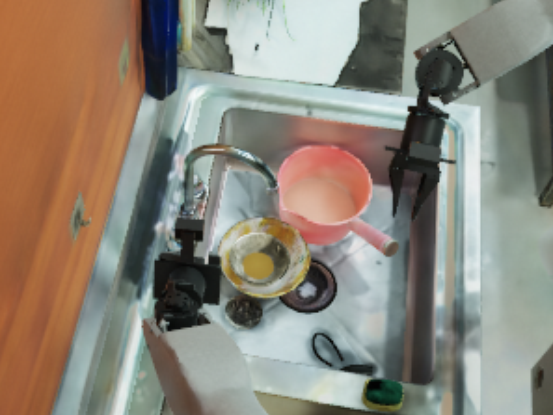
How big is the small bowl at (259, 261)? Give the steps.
Real span ≈ 10.9 cm
Edges: (238, 238), (279, 278)
Span in the image = √((279 − 238)² + (278 − 238)²) = 57 px
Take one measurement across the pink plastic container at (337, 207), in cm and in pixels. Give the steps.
Real span ≈ 18.0 cm
Edges: (332, 243), (347, 152)
Span in the image = √((347 − 332)² + (243 − 152)²) = 92 px
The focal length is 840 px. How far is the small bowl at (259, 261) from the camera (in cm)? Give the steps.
Distance from the camera = focal length × real span ÷ span in the image = 840 × 10.9 ÷ 57 = 160.6 cm
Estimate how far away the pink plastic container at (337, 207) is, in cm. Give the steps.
Distance from the camera = focal length × real span ÷ span in the image = 840 × 18.0 ÷ 92 = 164.3 cm
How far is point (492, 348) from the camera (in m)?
2.14
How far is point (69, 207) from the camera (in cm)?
110.4
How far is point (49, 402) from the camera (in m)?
1.16
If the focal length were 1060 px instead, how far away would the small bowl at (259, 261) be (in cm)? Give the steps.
Distance from the camera = focal length × real span ÷ span in the image = 1060 × 10.9 ÷ 57 = 202.7 cm
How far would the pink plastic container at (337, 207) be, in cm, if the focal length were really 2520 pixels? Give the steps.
Distance from the camera = focal length × real span ÷ span in the image = 2520 × 18.0 ÷ 92 = 493.0 cm
